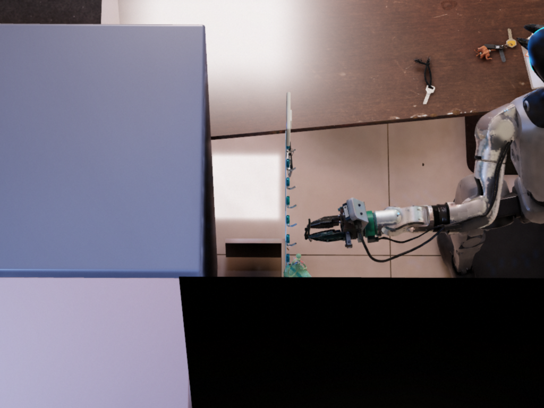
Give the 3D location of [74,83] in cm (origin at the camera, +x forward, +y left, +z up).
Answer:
(417.6, 40.0, 24.4)

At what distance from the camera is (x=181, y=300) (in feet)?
8.355

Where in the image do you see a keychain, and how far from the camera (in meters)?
(484, 48), 4.912 meters

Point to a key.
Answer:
(428, 93)

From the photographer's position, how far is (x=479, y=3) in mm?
4979

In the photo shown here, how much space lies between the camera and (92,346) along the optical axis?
3.049 meters

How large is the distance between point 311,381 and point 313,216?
2.731m

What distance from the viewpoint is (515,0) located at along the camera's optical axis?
4983mm

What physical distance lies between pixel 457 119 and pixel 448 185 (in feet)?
0.651

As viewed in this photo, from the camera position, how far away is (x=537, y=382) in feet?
9.321

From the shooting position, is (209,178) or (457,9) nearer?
(209,178)

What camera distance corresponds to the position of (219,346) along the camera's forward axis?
8.871 feet

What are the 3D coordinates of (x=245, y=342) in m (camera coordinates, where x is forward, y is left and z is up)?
(2.692, 0.035, -0.181)

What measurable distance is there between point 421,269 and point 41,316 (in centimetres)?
254.5

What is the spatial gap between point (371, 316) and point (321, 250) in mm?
2922

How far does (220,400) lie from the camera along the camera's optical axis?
2918mm

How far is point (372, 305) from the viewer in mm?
2560

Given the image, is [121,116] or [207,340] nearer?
[207,340]
